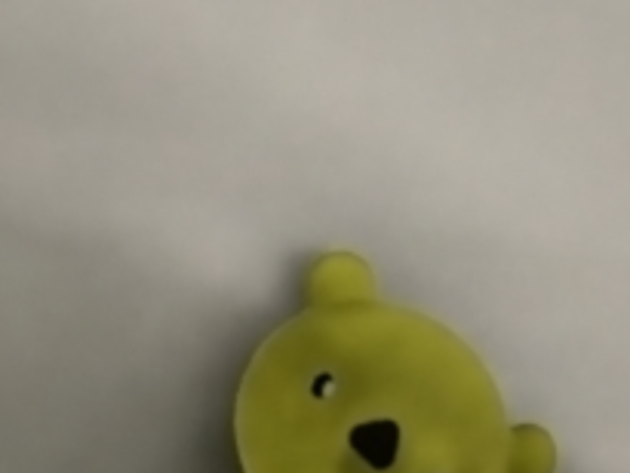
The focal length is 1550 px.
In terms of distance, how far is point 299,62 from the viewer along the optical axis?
0.946ft

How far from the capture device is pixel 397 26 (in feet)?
0.953

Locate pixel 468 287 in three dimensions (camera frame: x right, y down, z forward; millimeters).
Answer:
(28, 9, 291)

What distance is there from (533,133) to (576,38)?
19 millimetres

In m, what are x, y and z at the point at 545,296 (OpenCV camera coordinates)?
(0.042, 0.011, 0.292)

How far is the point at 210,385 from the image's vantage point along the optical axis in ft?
0.934

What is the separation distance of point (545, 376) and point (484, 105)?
0.051m

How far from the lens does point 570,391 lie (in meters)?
0.292

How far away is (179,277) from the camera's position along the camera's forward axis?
0.285 meters

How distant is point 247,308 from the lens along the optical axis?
11.26 inches

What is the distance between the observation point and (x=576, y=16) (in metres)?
0.294

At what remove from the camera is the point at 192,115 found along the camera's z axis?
0.938 feet

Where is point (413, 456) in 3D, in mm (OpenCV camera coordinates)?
(15, 35, 248)

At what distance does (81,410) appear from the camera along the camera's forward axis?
0.282 meters
